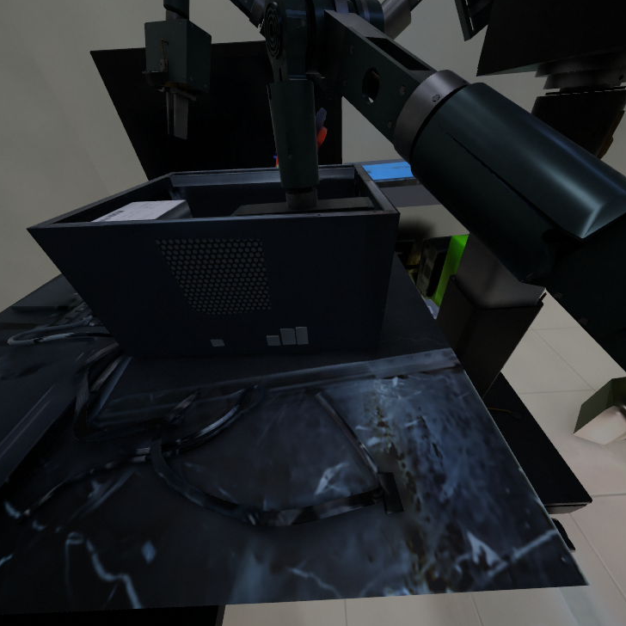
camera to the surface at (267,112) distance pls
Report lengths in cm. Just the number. 82.2
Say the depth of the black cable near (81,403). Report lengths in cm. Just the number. 30.1
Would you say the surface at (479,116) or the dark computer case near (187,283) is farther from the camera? dark computer case near (187,283)
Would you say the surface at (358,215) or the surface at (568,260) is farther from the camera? surface at (358,215)
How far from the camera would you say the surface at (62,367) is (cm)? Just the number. 34.8
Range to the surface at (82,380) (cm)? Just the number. 32.5
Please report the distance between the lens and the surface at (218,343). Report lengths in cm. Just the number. 34.4
